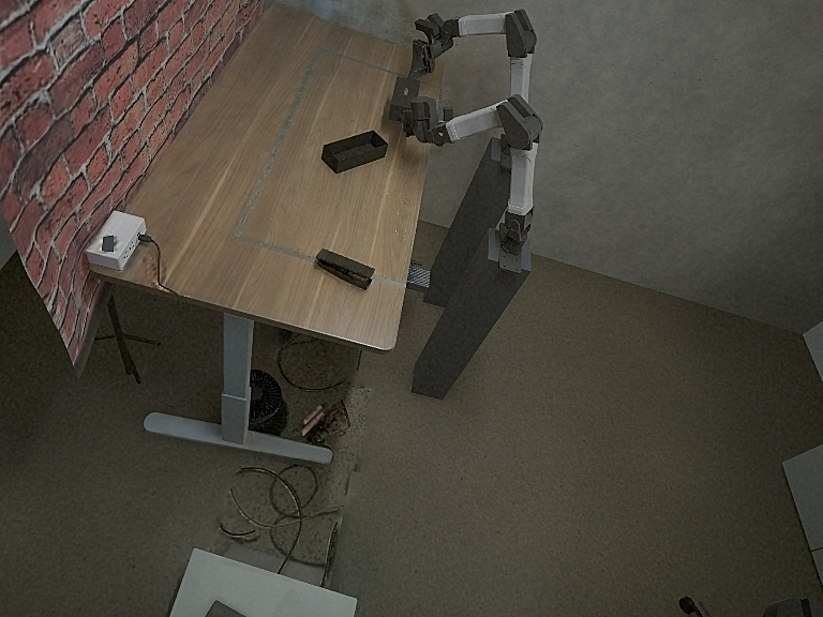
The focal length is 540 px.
Which lies at a shorter distance from the camera: the white power strip at (108, 241) or the black box at (356, 146)?
Answer:
white power strip
Guess how far the black stapler at (360, 275) is from the lens. [metres] Leave out the unit.
Answer:
1.36
what length is the white power strip at (108, 241)
[metres] Leave out the unit.
Answer:
0.14
